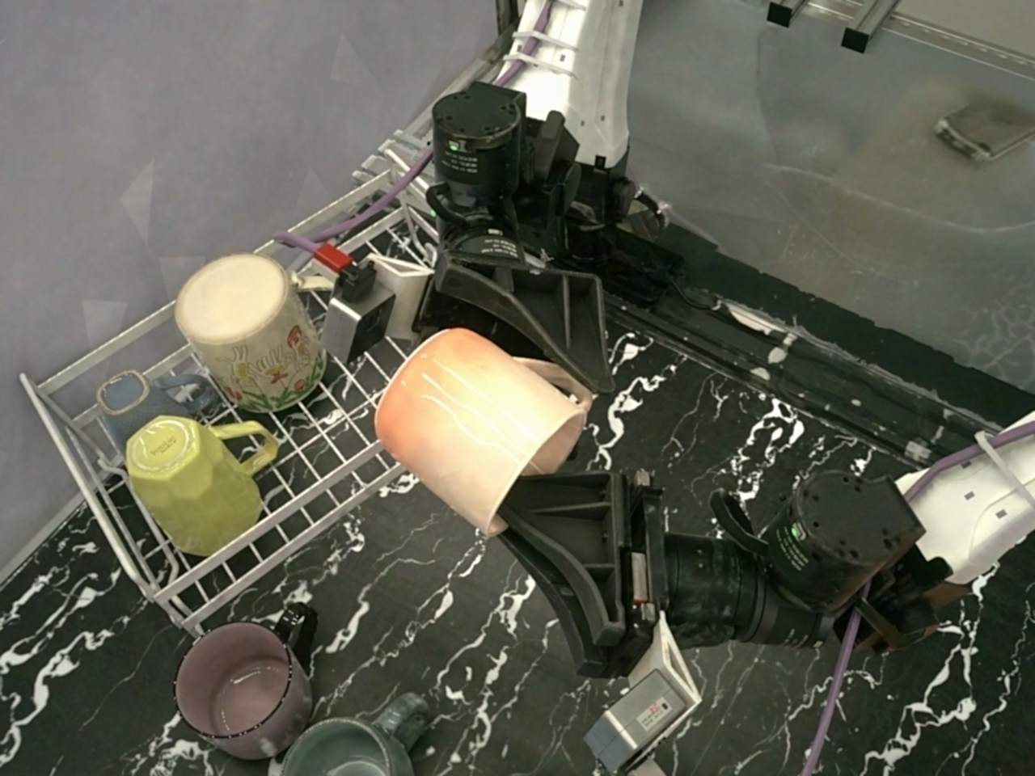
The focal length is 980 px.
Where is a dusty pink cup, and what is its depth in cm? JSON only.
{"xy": [250, 712], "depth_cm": 79.8}
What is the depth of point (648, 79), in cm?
119.9
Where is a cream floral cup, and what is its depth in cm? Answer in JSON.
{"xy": [252, 354], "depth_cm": 83.9}
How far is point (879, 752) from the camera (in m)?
0.765
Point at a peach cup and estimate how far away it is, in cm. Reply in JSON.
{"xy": [483, 394], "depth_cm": 51.4}
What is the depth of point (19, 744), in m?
0.802
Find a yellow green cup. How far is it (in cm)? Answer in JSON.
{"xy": [209, 503], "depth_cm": 78.3}
